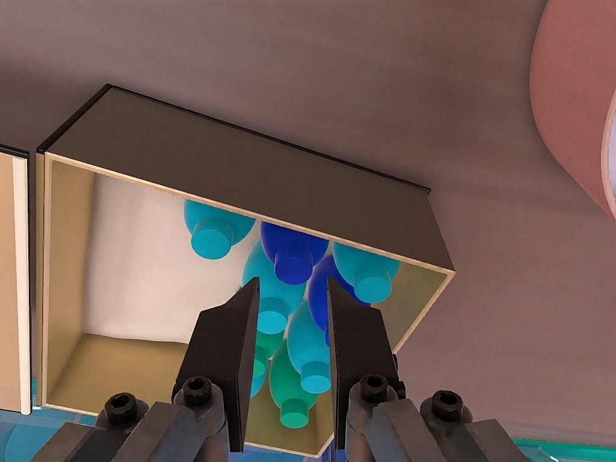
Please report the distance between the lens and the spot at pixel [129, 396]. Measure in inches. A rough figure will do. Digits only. 3
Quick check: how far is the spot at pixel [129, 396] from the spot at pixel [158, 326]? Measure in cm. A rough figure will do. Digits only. 16
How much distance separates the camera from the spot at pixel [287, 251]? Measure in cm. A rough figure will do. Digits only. 16
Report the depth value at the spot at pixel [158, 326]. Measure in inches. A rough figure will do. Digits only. 9
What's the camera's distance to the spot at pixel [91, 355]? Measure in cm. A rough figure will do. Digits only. 22
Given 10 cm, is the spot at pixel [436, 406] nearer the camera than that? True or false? true
